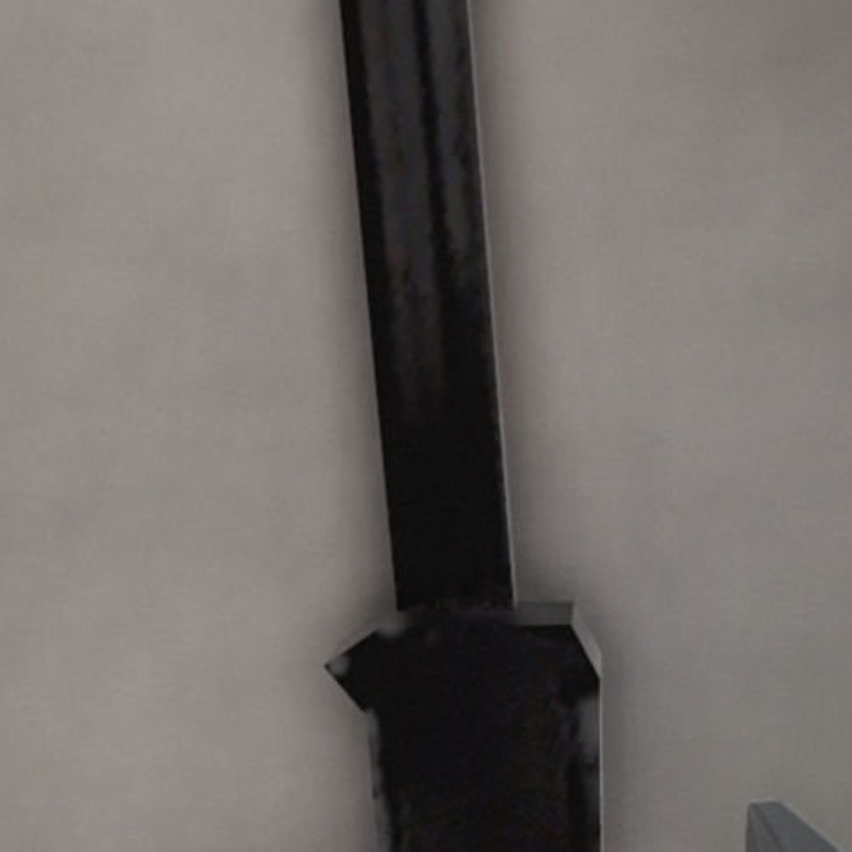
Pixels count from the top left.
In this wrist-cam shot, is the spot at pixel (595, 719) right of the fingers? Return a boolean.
True
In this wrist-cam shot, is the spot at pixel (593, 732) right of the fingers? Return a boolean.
True
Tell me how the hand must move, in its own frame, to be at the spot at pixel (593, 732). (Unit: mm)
15 millimeters to the right, 15 millimeters down, 40 millimeters forward
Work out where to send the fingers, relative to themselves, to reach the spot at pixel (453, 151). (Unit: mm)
0 millimeters to the left, 52 millimeters up, 67 millimeters forward
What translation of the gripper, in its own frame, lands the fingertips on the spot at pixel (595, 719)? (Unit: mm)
15 millimeters to the right, 13 millimeters down, 40 millimeters forward
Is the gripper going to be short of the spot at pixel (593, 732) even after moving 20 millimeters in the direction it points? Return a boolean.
True
